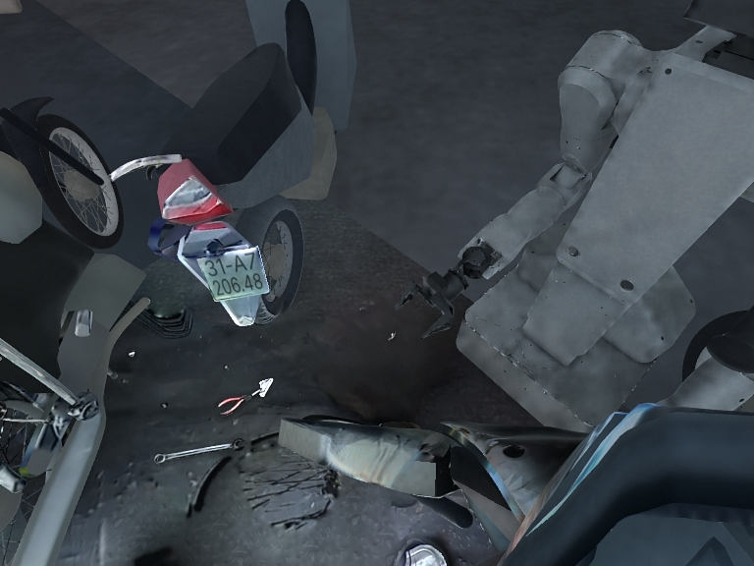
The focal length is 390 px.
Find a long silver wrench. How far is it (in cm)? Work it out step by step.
Position in the image: (227, 447)
Edges: (155, 458), (237, 444)
Apparent size = sqrt((237 - 155)^2 + (458 - 444)^2) = 83 px
Actual size: about 26.5 cm
Distance = focal length * actual size / apparent size = 390 * 26.5 / 83 = 124.5 cm
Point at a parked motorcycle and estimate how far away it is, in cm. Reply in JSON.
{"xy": [236, 149], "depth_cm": 91.7}
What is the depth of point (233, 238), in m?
1.039
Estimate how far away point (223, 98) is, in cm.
102.1
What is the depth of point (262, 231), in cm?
122.3
